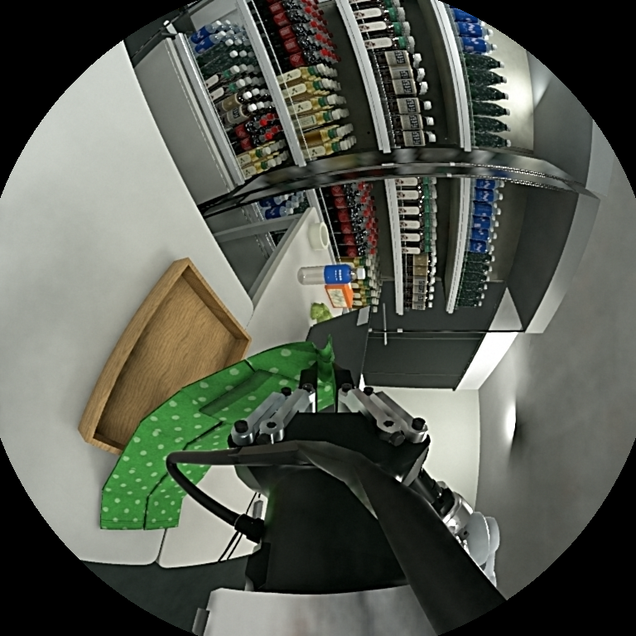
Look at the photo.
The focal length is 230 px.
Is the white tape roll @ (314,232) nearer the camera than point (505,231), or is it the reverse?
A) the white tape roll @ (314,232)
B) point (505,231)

A) the white tape roll @ (314,232)

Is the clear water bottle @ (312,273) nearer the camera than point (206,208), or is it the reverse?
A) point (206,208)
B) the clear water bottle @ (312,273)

B) the clear water bottle @ (312,273)

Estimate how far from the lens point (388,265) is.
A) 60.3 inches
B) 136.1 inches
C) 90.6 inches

A) 60.3 inches

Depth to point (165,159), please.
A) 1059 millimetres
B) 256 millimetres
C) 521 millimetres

B) 256 millimetres

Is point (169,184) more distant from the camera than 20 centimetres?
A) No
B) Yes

B) Yes

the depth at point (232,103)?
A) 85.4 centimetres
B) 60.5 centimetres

B) 60.5 centimetres

